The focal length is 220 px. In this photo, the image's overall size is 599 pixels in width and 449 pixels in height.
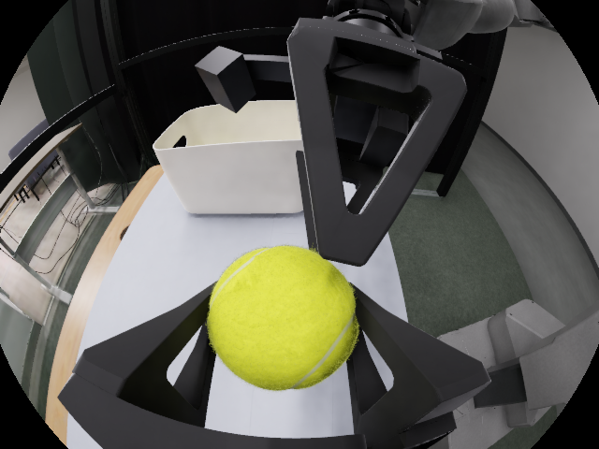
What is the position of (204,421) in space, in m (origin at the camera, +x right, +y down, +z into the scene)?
(-0.042, 0.087, 0.064)

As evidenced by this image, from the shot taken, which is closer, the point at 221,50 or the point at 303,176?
the point at 221,50

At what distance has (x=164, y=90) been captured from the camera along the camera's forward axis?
1.047m

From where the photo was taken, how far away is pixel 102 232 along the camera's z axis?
1.132 m

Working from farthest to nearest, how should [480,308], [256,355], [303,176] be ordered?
1. [480,308]
2. [303,176]
3. [256,355]

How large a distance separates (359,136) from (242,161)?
0.178 metres

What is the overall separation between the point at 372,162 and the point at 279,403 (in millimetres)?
262

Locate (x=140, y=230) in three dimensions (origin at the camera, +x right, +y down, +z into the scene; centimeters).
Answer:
(-30.7, 1.2, 35.4)

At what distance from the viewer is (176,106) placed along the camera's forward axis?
3.745 feet

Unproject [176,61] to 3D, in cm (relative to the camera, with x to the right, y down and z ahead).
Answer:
(-72.3, -95.9, 91.4)

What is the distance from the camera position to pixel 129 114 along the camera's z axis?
37.15 inches

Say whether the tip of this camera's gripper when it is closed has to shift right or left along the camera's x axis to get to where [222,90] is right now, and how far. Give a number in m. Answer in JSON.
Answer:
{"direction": "left", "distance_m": 0.041}

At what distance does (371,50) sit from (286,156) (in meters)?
0.234

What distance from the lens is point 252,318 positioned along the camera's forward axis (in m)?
0.064

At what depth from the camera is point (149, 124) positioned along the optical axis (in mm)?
1230

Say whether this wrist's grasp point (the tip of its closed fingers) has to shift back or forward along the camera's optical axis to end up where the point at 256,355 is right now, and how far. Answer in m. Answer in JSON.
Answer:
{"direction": "back", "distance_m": 0.047}

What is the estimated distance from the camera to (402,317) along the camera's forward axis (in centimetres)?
26.2

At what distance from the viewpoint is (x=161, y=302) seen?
0.875ft

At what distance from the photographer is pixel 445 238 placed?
1.149m

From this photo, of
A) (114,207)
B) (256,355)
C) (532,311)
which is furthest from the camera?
(114,207)

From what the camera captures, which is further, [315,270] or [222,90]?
[222,90]

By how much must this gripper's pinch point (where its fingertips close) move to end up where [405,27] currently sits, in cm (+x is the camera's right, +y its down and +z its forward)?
(10.0, -20.3, 1.4)

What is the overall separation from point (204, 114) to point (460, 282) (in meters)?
1.315

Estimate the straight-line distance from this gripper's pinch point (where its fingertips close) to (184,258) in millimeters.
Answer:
275

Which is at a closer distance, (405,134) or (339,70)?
(339,70)

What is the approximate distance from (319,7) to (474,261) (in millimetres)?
1653

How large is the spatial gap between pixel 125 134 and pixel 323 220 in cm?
180.9
